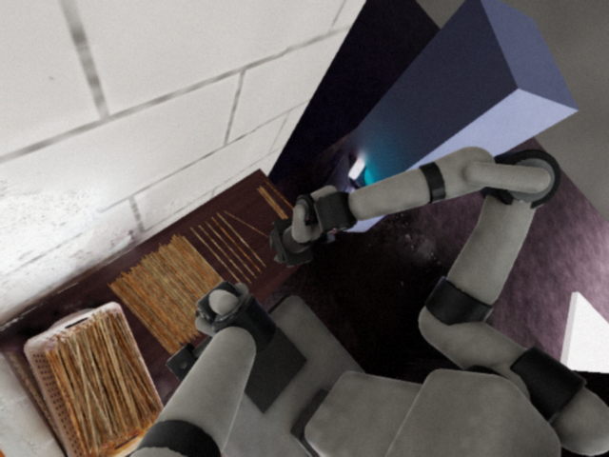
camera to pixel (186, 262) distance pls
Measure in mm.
750 millimetres
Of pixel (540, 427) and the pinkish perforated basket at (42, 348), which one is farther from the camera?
the pinkish perforated basket at (42, 348)
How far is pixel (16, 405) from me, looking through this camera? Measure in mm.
459 millimetres
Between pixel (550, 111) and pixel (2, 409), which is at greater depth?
pixel (550, 111)
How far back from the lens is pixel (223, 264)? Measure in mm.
785 millimetres
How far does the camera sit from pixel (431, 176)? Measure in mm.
435 millimetres
